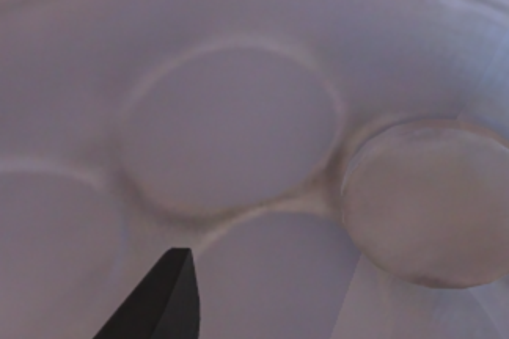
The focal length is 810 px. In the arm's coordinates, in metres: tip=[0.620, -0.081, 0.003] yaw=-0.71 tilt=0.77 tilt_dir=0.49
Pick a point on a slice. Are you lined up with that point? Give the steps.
Slice: pixel (456, 201)
Going straight down, the gripper lands at: (283, 237)
Error right in the image ≈ 0.030 m
Error up in the image ≈ 0.008 m
Image right, in the arm's axes = (cos(yaw), sin(yaw)) = (cos(-0.71), sin(-0.71)) = (0.758, -0.652)
Image up, in the arm's axes = (-sin(yaw), cos(yaw)) = (0.652, 0.758)
Move = error right × image right + error up × image up = 0.030 × (0.758, -0.652) + 0.008 × (0.652, 0.758) = (0.028, -0.013) m
Target = tip + move = (0.620, -0.081) + (0.028, -0.013) = (0.648, -0.094) m
Distance to move = √(0.028² + (-0.013)²) = 0.031 m
Lined up (within 0.02 m)? 0.031 ≥ 0.02, so no
